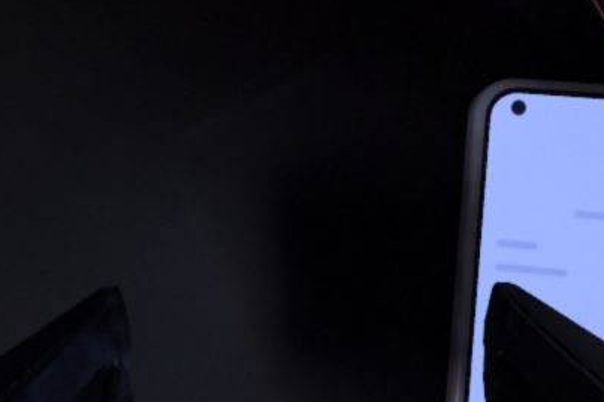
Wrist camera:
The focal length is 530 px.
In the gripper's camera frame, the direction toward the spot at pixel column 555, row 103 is up.
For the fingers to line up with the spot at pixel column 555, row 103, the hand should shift 7.9 centimeters right.
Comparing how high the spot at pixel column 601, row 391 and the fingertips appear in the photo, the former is lower.
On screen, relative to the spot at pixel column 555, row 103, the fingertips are lower.
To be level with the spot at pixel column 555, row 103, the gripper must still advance 8.1 centimeters.
